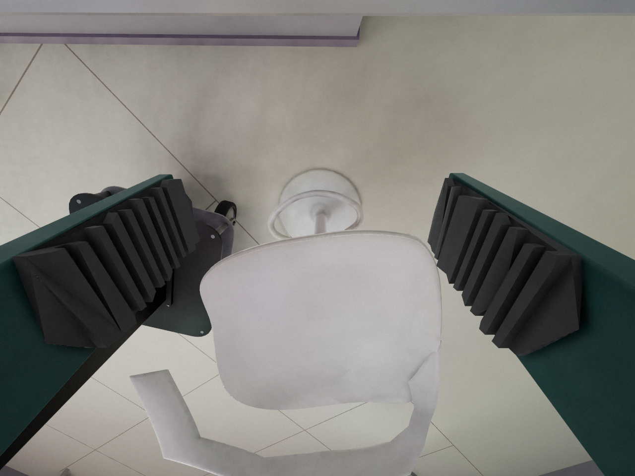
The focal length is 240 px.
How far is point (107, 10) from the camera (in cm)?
24.2
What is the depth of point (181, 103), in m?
0.94
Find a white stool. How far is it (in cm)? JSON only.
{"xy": [376, 305], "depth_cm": 41.3}
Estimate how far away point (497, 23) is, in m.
0.81
